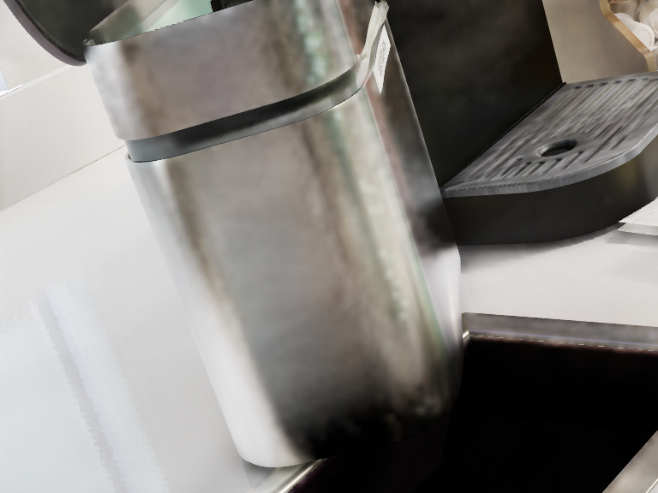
What's the front-to-back distance from point (151,112) to the drip tray at (613,115), relative to the camera? (in centimeters) Tell me briefly. About 28.0 centimeters further away.
From the camera's point of view, how much farther is point (652,195) than point (212,73)? (in centimeters) Tell me briefly. Around 23.4 centimeters deeper.
does the container at (355,355) exceed 40 centimeters in distance from the camera yes
What's the distance to point (489,187) from the camera position? (in centimeters) Tell me briefly. The camera is 78.7 centimeters from point (489,187).
Tell me the distance from the camera to point (282,101). (in centimeters) Tell me briefly. About 55.7 centimeters from the camera.
Camera-to-point (377,1) range? (in centimeters) Tell me briefly. 77.0 centimeters.
Work out how far point (24,132) is from the camera's viewpoint. (in centimeters) Tell me briefly. The depth is 130.9 centimeters.
Distance of the drip tray at (613,115) relative to point (24,132)? (in centimeters) Tell me briefly. About 68.3 centimeters, straight-line.
